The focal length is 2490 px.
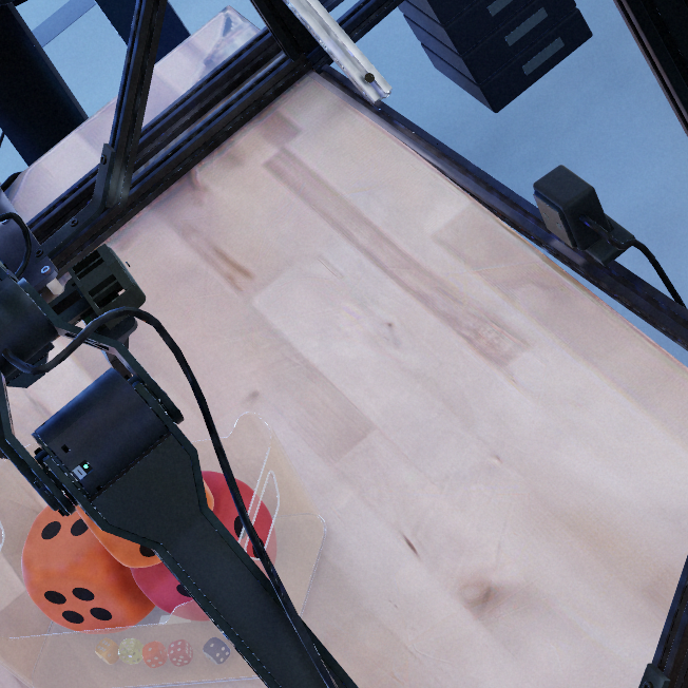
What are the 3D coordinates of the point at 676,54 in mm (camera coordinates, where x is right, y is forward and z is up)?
(173, 1291, 150)

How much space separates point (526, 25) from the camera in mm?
2288

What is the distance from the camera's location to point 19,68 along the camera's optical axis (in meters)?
2.60

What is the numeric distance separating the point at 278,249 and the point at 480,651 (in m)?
0.52

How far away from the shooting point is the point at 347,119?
7.073 feet

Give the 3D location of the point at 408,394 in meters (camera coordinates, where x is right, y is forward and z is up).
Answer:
(0.049, 1.880, -0.038)

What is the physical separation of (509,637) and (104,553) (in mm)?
316

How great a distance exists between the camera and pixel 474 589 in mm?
1713

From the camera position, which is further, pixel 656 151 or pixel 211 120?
pixel 656 151

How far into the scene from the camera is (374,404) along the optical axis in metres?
1.89

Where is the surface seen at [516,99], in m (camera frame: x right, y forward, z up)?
(0.244, 3.517, 0.345)

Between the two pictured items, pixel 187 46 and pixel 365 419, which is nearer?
pixel 365 419

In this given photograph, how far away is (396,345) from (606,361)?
7.64 inches

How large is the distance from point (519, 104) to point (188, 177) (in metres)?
1.36

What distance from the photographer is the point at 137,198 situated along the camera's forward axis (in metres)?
2.21

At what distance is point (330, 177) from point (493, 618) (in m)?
0.55

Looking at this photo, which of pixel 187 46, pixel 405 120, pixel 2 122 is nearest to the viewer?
pixel 405 120

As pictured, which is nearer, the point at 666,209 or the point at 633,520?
the point at 633,520

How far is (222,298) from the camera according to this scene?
81.53 inches

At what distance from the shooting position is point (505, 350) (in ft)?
6.11

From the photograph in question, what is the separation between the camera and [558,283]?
6.178 ft

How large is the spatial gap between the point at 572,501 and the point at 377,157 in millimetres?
478

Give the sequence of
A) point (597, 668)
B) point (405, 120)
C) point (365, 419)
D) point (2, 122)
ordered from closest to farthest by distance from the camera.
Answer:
point (597, 668) → point (365, 419) → point (405, 120) → point (2, 122)
